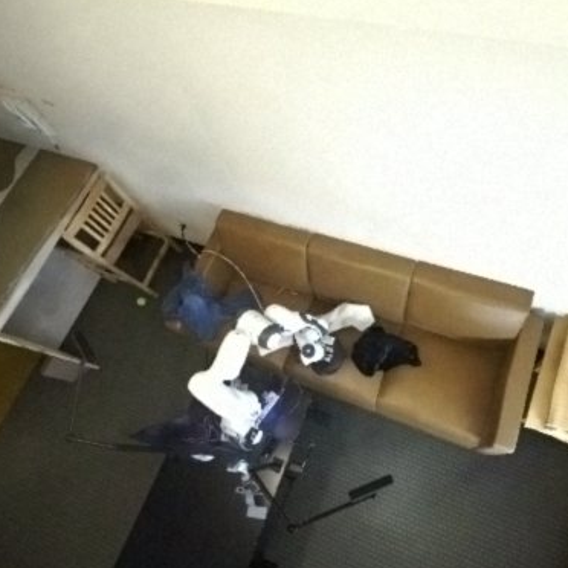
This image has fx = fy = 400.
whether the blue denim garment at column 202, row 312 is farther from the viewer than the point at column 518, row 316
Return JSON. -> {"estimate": true}
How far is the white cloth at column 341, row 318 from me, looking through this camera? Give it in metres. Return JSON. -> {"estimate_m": 2.30}
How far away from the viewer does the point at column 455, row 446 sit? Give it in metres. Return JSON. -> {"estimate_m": 2.28}
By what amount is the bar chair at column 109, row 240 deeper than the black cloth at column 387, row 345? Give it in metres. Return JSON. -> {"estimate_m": 0.65}
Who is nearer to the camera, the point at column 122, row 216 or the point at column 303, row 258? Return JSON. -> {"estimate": "point at column 303, row 258"}
